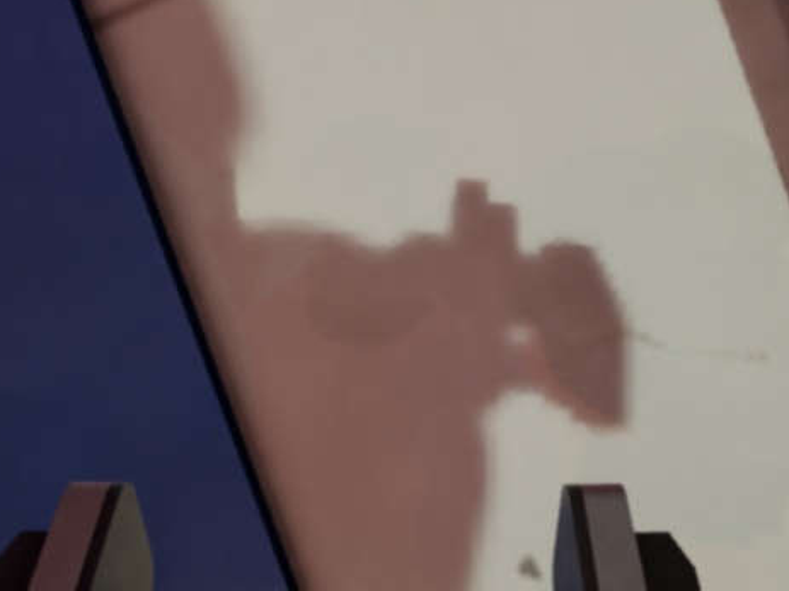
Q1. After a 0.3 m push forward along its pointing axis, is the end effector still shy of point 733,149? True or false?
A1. false

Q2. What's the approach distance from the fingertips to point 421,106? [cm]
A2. ~13.8 cm

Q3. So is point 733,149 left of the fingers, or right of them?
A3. right

